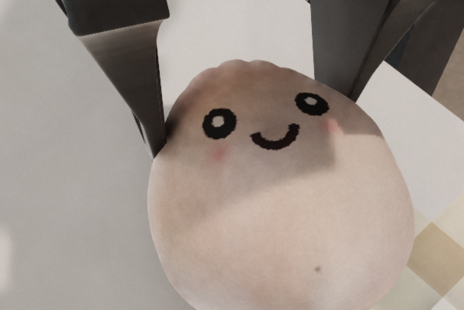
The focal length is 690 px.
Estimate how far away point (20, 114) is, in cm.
34.5
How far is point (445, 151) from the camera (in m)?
0.329
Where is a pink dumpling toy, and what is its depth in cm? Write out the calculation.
Pixel: (271, 190)
Opposite edges: (152, 162), (412, 245)
Apparent size = √((412 - 152)² + (245 - 162)²) = 273 px
Real size ≈ 8.7 cm
Depth = focal length × real size / apparent size = 690 × 8.7 / 273 = 22.0 cm
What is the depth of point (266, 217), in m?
0.204
